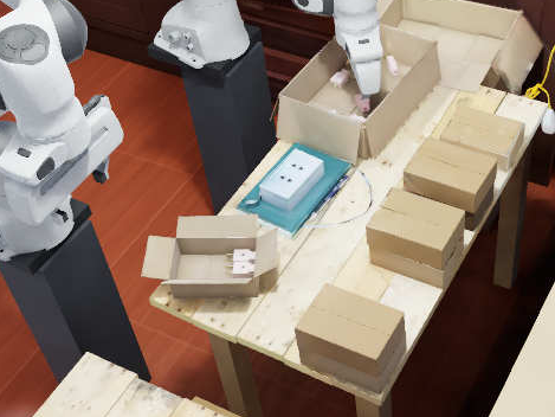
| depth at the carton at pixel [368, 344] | 142 cm |
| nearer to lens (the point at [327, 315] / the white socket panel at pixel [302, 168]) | The point at [327, 315] |
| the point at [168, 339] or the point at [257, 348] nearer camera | The point at [257, 348] |
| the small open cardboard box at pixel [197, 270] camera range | 170 cm |
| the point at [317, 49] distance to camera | 256 cm |
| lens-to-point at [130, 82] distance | 303 cm |
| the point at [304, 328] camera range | 146 cm |
